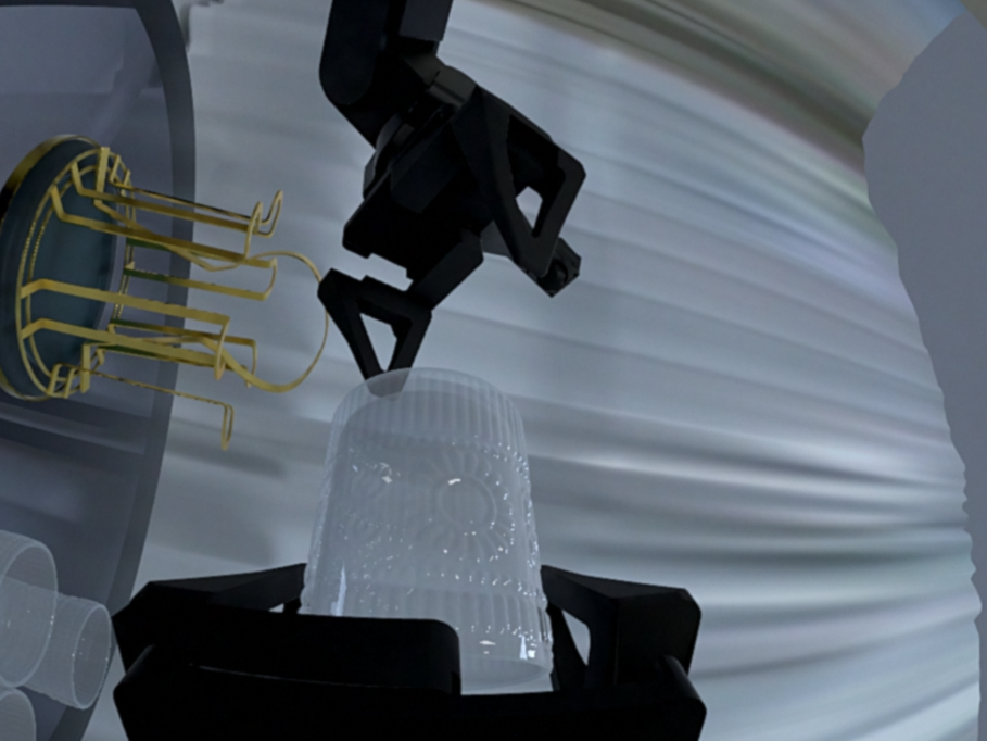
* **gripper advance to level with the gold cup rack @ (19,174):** 4.2 in
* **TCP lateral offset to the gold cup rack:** 10.0 in to the left
